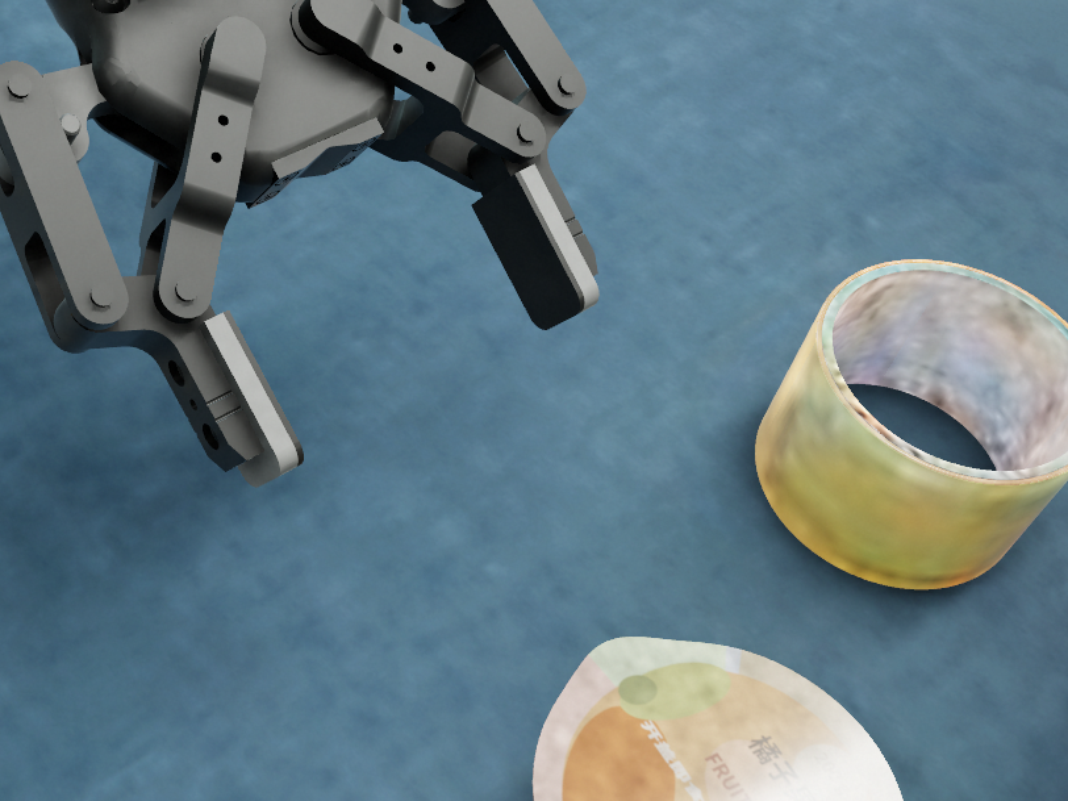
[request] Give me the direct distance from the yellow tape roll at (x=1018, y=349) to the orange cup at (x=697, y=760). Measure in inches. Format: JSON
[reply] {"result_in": 8.1}
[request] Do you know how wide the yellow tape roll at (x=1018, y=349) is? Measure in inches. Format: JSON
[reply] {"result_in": 3.2}
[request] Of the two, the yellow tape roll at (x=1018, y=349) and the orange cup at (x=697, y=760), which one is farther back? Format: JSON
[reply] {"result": "yellow tape roll"}
